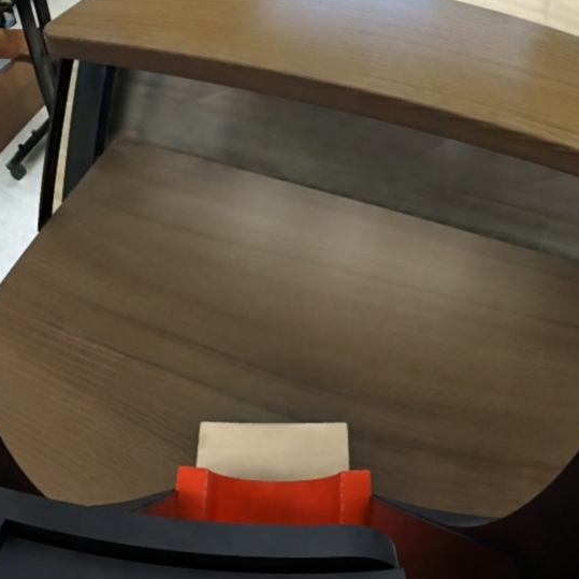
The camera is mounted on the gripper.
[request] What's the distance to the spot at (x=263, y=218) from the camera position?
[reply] It's 33.6 cm away.
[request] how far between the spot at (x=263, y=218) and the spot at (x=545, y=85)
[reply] Close to 20.3 cm.
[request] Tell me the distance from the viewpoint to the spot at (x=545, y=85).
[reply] 22.6 cm.
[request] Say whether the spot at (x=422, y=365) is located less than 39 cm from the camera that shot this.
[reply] Yes
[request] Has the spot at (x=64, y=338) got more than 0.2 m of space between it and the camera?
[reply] Yes
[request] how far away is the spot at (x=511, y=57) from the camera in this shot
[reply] I'd estimate 24.1 cm.
